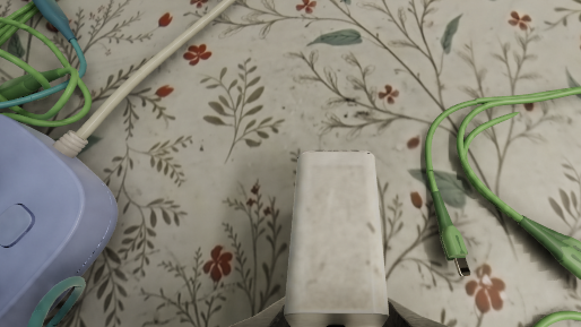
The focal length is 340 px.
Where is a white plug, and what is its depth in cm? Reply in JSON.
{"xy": [338, 285], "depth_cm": 10.0}
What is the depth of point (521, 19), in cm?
22.1
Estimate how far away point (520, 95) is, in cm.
19.5
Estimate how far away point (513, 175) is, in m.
0.178
